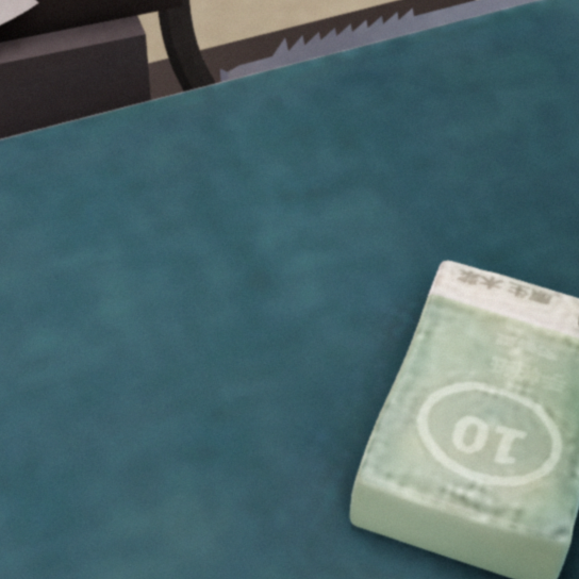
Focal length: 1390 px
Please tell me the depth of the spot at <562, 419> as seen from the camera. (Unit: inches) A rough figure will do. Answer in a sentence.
From the viewpoint of this photo, the spot at <562, 419> is 13 inches away.
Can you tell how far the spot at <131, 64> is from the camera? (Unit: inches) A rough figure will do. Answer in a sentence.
The z-distance from the camera to the spot at <131, 64> is 18 inches.
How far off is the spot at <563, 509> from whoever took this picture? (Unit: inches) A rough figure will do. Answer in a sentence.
The z-distance from the camera to the spot at <563, 509> is 13 inches.
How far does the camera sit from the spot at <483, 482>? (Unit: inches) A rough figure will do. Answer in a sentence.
Along the camera's viewing axis, the spot at <483, 482> is 13 inches out.
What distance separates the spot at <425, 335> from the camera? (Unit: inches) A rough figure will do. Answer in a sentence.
Along the camera's viewing axis, the spot at <425, 335> is 14 inches out.
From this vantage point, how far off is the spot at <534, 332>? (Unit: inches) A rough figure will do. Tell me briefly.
The scene depth at the spot at <534, 332> is 14 inches.
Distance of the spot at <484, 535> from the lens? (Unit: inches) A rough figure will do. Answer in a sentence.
From where the picture was taken, the spot at <484, 535> is about 13 inches away.
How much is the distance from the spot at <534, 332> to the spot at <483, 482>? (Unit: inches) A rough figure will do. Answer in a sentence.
distance from the spot at <534, 332> to the spot at <483, 482> is roughly 2 inches
